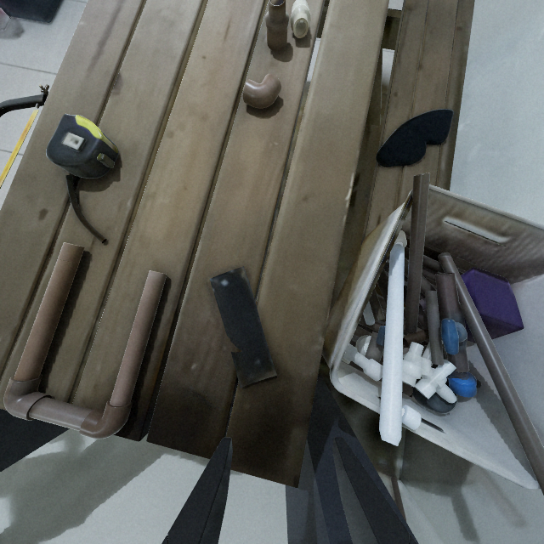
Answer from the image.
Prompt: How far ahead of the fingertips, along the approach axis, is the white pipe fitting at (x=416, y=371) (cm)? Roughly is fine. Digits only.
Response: 22

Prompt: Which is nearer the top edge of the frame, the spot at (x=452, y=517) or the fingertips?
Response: the fingertips

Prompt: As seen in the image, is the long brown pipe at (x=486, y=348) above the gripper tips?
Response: yes

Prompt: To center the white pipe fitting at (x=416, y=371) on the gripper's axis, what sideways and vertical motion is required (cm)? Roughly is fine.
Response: right by 25, down by 16

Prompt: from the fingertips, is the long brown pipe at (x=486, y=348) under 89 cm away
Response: yes

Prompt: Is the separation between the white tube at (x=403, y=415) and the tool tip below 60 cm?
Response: yes

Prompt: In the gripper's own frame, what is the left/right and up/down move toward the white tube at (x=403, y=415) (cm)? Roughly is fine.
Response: right by 17, down by 15

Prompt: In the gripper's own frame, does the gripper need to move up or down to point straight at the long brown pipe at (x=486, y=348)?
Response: down

